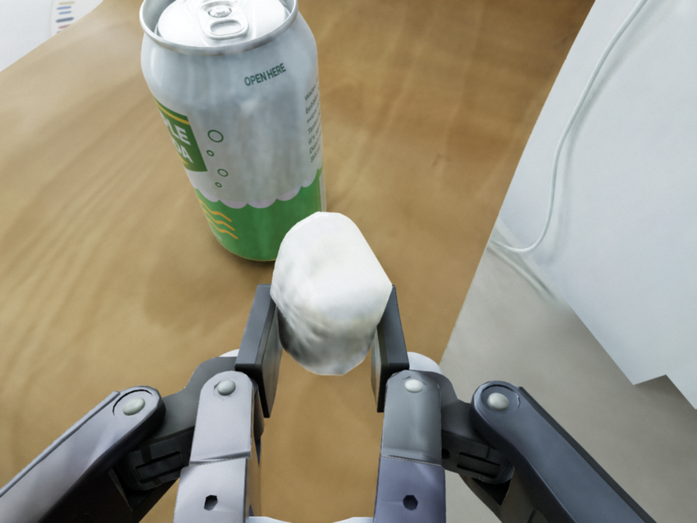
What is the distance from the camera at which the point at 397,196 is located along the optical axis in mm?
259

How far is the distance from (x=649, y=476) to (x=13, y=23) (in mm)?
1876

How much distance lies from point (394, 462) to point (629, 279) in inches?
30.13

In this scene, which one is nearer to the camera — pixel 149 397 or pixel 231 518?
pixel 231 518

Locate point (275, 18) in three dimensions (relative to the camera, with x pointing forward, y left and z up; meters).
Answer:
(0.151, 0.026, 0.086)

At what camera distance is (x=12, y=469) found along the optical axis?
0.191 m

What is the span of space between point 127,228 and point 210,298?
7.0cm

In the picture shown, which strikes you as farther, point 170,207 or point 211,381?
point 170,207

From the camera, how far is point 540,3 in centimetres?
26.5

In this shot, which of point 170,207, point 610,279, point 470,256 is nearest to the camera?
point 470,256

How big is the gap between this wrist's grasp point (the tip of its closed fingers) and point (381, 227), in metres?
0.112

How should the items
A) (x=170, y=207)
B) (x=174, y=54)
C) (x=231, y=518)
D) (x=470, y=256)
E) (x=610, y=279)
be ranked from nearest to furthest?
(x=231, y=518)
(x=174, y=54)
(x=470, y=256)
(x=170, y=207)
(x=610, y=279)

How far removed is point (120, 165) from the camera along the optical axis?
0.884 feet

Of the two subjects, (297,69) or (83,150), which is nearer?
(297,69)

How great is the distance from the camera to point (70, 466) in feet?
0.270

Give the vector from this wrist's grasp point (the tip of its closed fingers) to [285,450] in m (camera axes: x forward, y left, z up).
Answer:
(0.044, 0.021, -0.069)

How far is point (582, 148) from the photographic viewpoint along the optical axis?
2.226 feet

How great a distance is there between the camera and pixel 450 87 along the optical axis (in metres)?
0.295

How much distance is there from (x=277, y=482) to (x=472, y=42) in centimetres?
29.0

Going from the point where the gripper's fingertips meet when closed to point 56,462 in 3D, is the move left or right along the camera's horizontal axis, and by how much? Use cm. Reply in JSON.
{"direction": "left", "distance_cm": 5.0}

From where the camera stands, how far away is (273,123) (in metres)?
0.157

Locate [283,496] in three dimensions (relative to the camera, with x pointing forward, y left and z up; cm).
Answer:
(17.9, 2.7, -9.8)

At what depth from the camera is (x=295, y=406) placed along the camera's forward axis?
0.196m

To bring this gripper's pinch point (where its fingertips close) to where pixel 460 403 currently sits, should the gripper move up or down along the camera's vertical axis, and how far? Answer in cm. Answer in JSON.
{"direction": "down", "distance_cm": 2.0}

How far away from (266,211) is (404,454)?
0.134 metres

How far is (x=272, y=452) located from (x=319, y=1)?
1.003ft

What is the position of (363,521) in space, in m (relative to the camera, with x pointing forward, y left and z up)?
(0.076, -0.003, -0.046)
